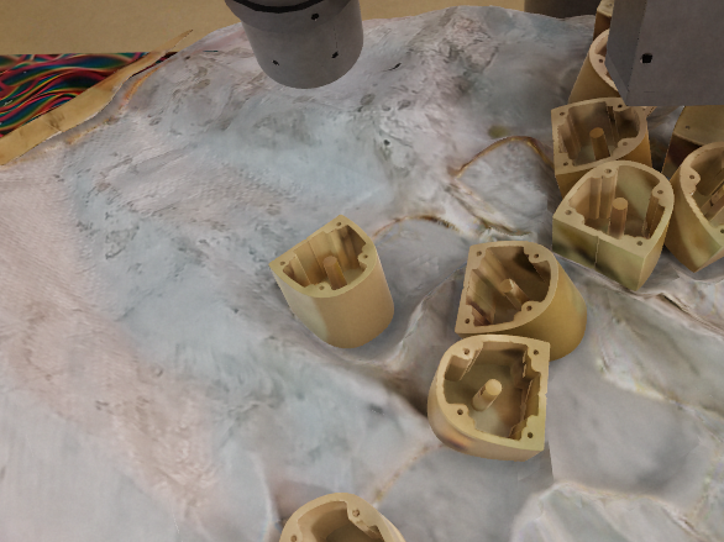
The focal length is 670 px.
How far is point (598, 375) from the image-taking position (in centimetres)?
30.7

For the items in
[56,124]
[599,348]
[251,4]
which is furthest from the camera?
[56,124]

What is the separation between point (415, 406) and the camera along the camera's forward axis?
1.015ft

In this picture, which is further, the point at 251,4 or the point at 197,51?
the point at 197,51

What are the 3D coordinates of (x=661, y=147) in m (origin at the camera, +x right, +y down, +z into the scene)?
(0.166, -0.069, 0.367)

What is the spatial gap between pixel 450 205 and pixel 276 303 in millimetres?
109

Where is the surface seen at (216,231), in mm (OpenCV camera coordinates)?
(-85, -23, 393)

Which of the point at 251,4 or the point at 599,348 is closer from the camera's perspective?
the point at 251,4

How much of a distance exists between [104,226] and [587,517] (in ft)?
1.017

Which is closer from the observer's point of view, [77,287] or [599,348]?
[599,348]

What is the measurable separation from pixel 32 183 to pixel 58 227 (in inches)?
1.43

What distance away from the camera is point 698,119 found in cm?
33.4

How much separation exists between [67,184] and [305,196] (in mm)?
153

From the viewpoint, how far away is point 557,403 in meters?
0.302

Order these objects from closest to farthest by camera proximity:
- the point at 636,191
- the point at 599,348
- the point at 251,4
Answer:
the point at 251,4, the point at 599,348, the point at 636,191

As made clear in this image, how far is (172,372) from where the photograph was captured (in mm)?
345

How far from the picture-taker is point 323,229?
0.340m

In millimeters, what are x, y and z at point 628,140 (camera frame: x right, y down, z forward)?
(132, -65, 327)

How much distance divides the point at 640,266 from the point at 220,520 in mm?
214

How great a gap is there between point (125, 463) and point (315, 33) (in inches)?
7.79

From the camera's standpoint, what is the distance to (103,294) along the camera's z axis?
377 millimetres

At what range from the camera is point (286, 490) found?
29.6 cm

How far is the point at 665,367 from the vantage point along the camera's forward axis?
0.295 metres
